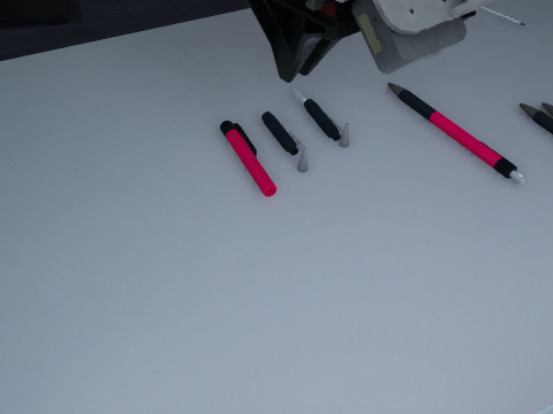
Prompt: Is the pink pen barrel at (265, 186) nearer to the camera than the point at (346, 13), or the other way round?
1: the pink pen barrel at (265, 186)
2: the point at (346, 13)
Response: 2

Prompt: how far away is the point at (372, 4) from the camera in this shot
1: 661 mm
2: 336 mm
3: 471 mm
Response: 2

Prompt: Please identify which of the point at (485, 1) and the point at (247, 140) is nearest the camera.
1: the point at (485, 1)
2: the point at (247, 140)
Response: 1

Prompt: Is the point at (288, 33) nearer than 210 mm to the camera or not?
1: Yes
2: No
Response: 2

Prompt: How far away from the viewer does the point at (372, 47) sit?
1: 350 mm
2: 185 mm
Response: 1

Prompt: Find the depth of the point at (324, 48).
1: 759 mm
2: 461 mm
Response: 2

